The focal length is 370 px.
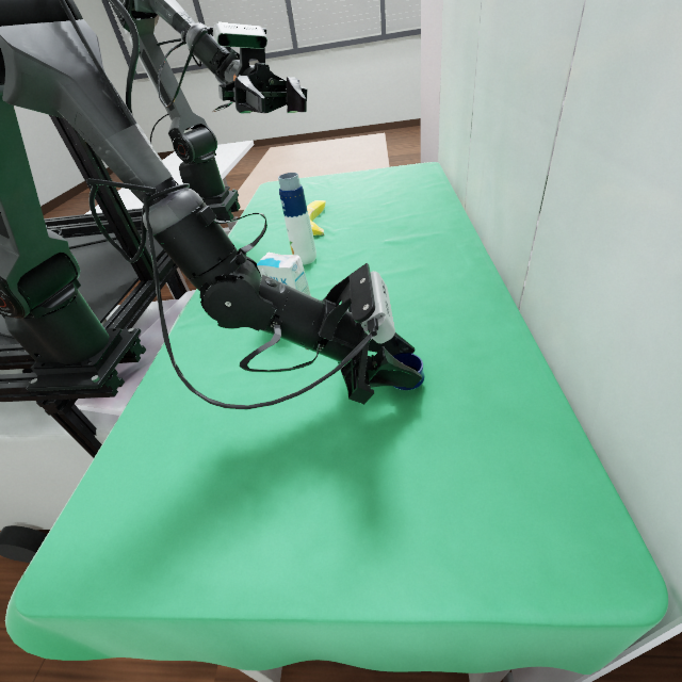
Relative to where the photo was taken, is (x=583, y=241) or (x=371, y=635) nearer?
(x=371, y=635)

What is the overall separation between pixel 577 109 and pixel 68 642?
747mm

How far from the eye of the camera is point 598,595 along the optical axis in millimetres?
296

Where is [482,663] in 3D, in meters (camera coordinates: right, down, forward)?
(0.136, 0.310, 0.359)

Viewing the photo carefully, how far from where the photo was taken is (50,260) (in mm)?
464

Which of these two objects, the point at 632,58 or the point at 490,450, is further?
the point at 490,450

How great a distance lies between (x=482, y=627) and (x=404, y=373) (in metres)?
0.238

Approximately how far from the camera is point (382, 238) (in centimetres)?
81.6

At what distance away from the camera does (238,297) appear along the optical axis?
0.363m

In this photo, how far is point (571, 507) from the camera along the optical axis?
34.7cm

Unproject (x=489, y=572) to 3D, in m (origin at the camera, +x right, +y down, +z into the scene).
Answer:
(0.126, 0.196, 0.317)

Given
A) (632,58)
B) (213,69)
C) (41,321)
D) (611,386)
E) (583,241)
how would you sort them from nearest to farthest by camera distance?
(632,58), (611,386), (583,241), (41,321), (213,69)

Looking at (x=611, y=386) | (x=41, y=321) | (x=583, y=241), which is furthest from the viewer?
(x=41, y=321)

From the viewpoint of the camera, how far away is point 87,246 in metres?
0.982

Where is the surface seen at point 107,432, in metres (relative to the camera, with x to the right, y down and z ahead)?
(-0.492, 0.192, 0.785)

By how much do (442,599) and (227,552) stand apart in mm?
198

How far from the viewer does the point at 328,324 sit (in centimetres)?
39.0

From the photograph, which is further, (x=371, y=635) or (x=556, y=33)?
(x=556, y=33)

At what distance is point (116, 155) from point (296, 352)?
1.090 feet

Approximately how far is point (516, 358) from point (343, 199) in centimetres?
70.0

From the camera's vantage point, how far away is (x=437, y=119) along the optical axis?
1.562 m

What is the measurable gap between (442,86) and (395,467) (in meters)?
1.065

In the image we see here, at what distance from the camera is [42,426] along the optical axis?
2.680 feet
